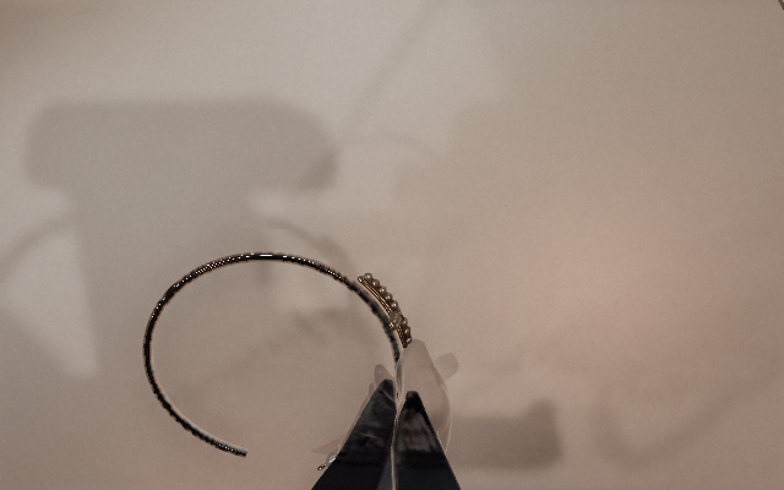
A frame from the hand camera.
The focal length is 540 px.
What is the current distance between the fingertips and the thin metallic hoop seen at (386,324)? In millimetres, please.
around 16 millimetres
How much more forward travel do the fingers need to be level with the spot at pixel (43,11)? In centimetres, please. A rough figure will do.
around 9 centimetres
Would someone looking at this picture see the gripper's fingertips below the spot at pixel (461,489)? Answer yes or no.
no
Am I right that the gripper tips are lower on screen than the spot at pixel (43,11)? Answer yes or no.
yes
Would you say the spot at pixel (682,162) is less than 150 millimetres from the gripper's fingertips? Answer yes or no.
yes
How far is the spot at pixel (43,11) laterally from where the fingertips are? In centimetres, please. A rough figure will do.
left by 11 centimetres
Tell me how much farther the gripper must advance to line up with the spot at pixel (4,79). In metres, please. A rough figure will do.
around 0.08 metres
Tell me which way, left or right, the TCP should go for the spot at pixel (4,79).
left
